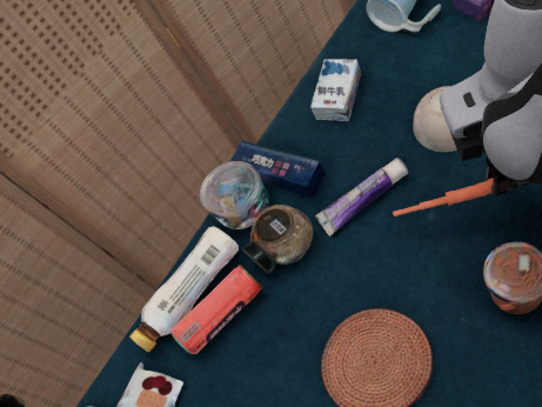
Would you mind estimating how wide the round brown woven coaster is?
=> 160 millimetres.
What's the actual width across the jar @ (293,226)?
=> 98 millimetres.
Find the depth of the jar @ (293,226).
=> 960 millimetres.
